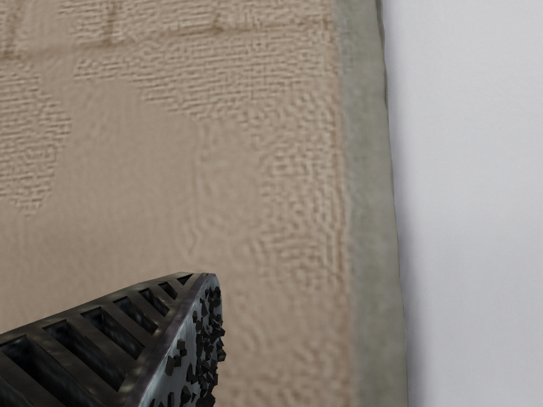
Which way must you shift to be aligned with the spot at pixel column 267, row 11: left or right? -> Left
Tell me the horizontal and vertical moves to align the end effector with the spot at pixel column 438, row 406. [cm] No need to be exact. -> Right: 2 cm / down: 5 cm
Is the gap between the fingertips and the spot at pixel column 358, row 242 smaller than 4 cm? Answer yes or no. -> No
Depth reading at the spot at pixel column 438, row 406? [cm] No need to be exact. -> 13 cm
